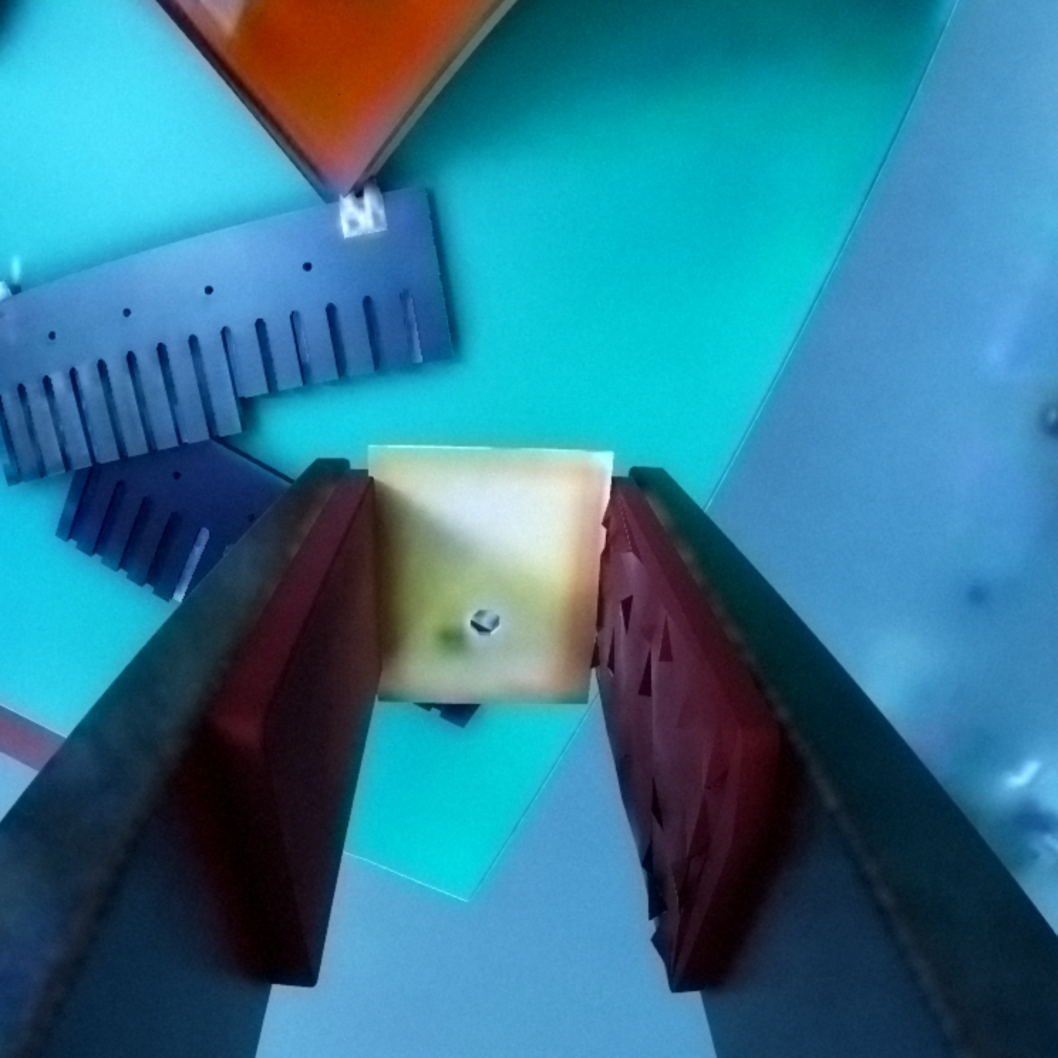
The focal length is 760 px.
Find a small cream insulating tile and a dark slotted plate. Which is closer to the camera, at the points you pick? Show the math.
Small cream insulating tile: at (526, 521), depth ≈ 7.2 cm
Dark slotted plate: at (145, 394), depth ≈ 20.4 cm
Depths: 7.2 < 20.4
Closer: small cream insulating tile
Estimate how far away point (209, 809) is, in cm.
3.3
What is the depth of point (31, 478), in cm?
21.1
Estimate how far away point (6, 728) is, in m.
0.769
